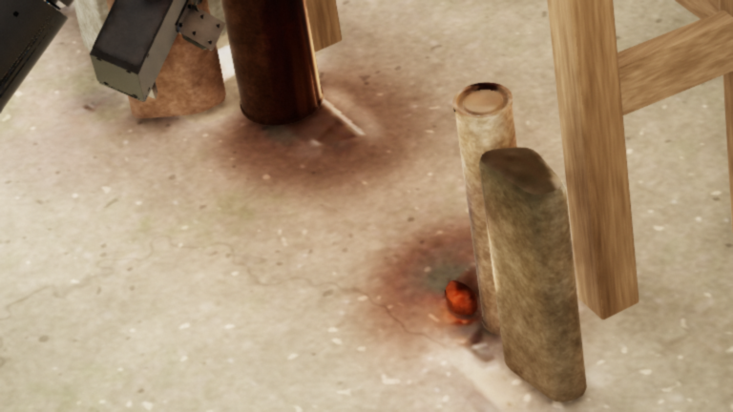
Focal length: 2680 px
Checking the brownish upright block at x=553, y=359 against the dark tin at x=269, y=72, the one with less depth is the brownish upright block.
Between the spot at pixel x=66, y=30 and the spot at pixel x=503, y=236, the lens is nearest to the spot at pixel x=503, y=236.
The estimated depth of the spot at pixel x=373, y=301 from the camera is 287 cm.
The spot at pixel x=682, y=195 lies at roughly 294 cm from the camera.
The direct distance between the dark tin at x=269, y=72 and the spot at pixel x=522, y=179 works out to 62 cm.
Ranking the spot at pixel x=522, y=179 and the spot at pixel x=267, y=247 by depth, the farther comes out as the spot at pixel x=267, y=247.
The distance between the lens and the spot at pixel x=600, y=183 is 269 cm.
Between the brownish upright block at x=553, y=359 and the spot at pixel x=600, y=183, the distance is 18 cm.
